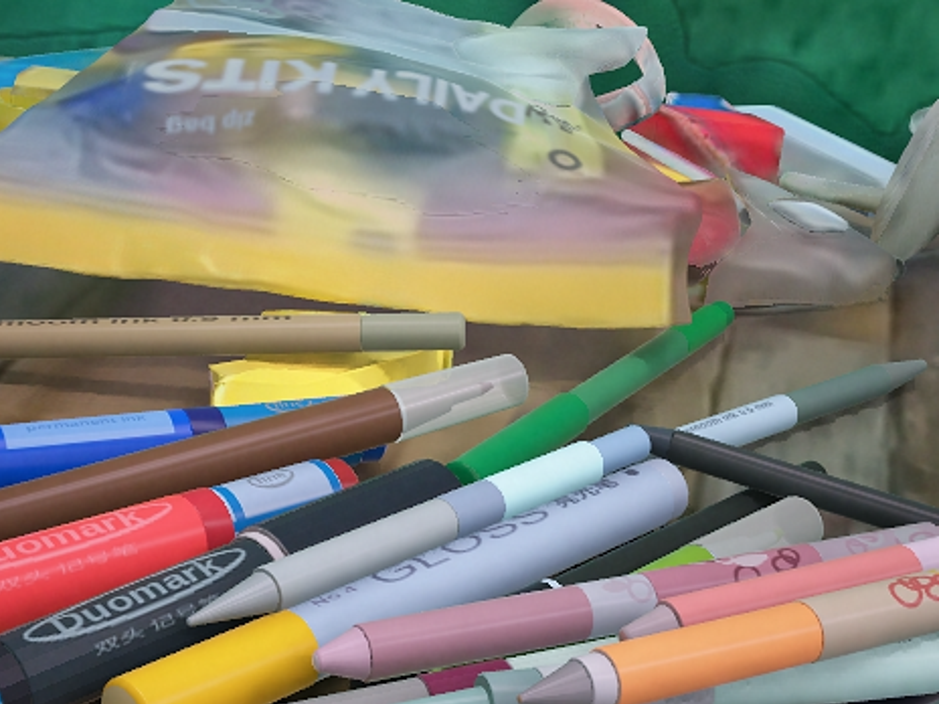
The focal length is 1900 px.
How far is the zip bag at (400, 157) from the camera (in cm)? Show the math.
Real span ≈ 17.4 cm
Edges: (18, 116), (685, 188)
Span in pixels = √((685 - 18)² + (188 - 116)²) = 671 px
Distance = focal length × real span / span in pixels = 1900 × 17.4 / 671 = 49.3 cm
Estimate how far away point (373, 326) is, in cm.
43.5
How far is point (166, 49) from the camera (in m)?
0.515
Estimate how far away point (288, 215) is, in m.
0.484
